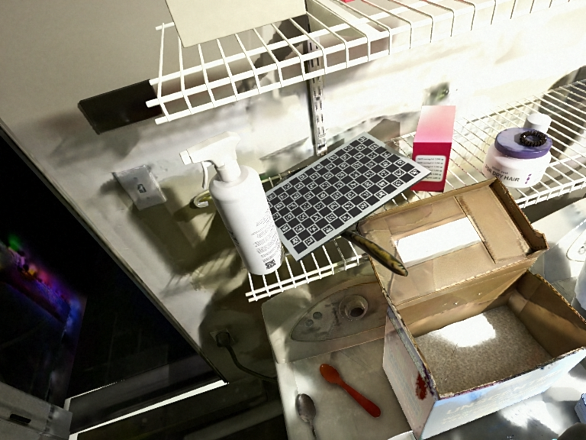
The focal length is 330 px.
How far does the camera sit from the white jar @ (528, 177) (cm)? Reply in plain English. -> It's 63.4 centimeters away.
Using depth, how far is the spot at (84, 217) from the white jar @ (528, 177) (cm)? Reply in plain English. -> About 94.7 centimeters, straight-line.
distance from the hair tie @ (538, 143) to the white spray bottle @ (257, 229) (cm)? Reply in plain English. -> Close to 53.4 centimeters.
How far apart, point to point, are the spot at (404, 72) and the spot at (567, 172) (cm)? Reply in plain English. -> approx 84.1 centimeters
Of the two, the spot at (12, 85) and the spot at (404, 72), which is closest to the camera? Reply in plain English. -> Closer: the spot at (12, 85)
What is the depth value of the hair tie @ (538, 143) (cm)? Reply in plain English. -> The camera is 60.4 centimeters from the hair tie @ (538, 143).
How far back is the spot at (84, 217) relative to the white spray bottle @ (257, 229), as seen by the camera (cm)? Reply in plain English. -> About 22.8 centimeters further away.
